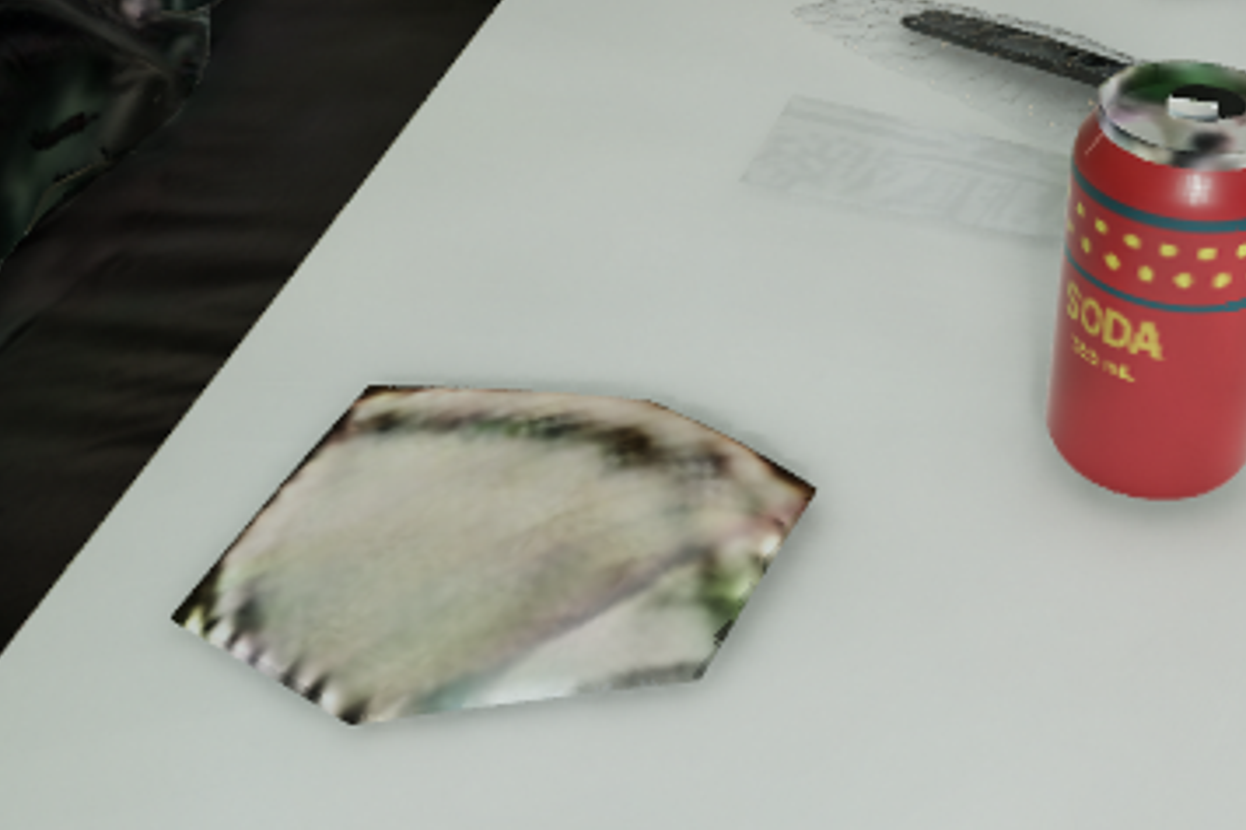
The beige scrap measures six inches across.
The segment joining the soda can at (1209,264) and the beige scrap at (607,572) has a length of seven inches.
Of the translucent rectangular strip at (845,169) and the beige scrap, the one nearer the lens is the beige scrap.
